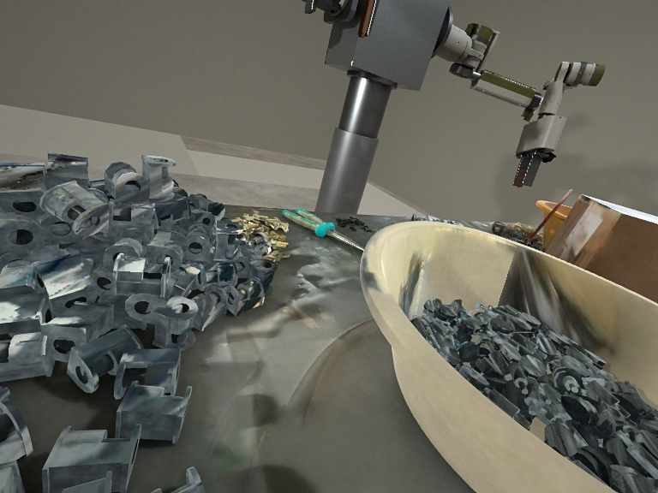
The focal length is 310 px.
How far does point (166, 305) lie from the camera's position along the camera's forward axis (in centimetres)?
26.5

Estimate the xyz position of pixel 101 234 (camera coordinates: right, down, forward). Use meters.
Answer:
(-0.229, -0.012, 0.310)

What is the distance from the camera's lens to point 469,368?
0.282m

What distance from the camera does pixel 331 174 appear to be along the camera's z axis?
3.420ft

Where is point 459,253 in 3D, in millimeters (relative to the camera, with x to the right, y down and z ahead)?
(192, 11, 452)

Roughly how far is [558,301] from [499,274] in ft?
0.266

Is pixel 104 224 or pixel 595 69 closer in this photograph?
pixel 104 224

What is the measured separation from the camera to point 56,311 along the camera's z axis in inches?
9.30

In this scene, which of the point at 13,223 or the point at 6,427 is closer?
the point at 6,427

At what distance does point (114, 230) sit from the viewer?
0.288m

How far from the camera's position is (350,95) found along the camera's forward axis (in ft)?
3.149

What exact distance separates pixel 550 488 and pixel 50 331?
0.304m

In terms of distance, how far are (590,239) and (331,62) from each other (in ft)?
2.664

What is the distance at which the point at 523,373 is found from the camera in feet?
0.912

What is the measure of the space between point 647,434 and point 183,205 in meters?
0.476

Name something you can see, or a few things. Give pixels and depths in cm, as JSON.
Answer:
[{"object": "grey metal component", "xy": [140, 278], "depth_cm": 24.9}]

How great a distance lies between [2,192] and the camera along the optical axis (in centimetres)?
23.5

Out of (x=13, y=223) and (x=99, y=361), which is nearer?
(x=99, y=361)
